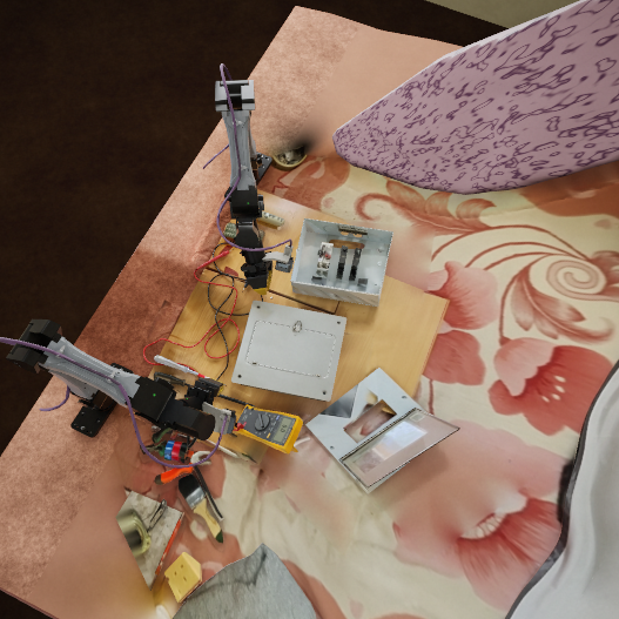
- the grey box cover seen at (281,363)_width: 0.26 m
- the grey open metal box seen at (351,283) z-depth: 1.56 m
